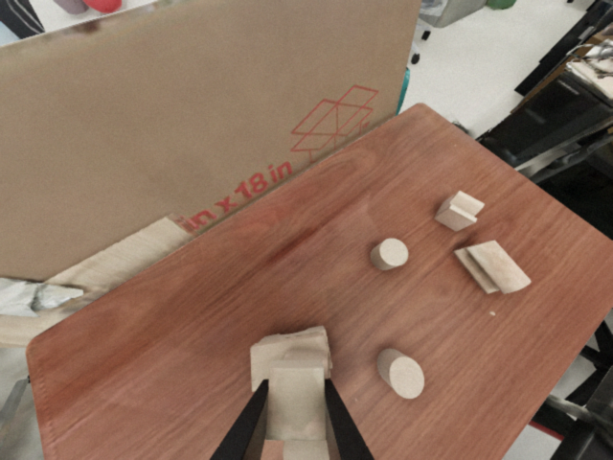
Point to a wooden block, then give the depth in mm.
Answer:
(300, 414), 92 mm

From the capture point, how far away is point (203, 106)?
16.5 centimetres

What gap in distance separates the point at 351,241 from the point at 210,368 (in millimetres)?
196

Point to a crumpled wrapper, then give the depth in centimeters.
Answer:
(29, 292), 18.0 centimeters

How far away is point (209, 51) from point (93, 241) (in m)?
0.21

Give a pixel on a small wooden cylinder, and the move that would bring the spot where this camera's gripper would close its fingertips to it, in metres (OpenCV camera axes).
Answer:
[408,381], offset (0.090, 0.037, 0.048)

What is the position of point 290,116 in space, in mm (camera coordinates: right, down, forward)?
(-19, -134, 219)

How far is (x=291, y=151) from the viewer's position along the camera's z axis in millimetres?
252

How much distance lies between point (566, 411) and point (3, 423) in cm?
150.7

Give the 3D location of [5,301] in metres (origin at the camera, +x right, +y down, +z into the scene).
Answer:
(-0.280, 0.066, 0.173)

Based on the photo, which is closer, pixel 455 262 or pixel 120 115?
pixel 120 115

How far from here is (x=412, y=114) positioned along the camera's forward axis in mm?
298

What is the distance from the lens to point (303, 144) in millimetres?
255

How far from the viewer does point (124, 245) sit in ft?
0.67

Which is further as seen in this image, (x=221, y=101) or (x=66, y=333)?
(x=66, y=333)

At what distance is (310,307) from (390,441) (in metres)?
0.13

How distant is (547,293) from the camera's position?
0.20 m

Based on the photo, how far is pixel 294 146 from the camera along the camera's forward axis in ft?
0.82

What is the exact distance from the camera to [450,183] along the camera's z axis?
0.25m

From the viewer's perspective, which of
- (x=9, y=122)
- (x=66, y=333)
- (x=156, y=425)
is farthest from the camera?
(x=66, y=333)
